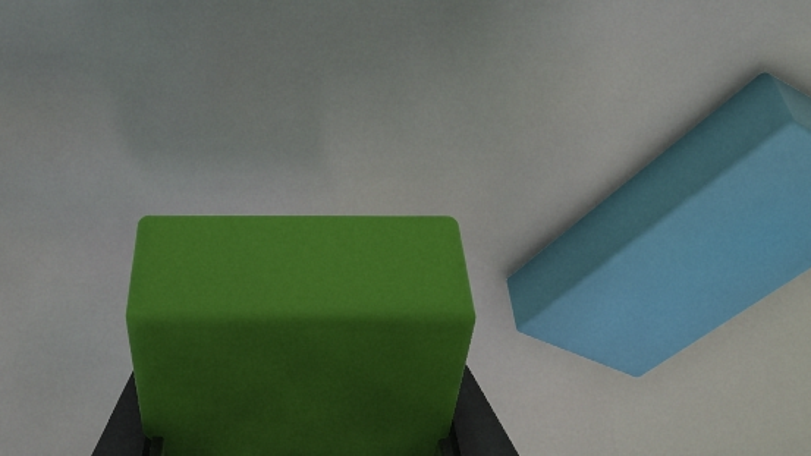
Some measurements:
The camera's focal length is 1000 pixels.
Should the hand be moved left or right to match up with the light blue block located at column 738, row 172?
Answer: right
How far ahead of the fingertips is the light blue block located at column 738, row 172, measured along the gripper's pointing direction in millimetres?
Answer: 46 millimeters
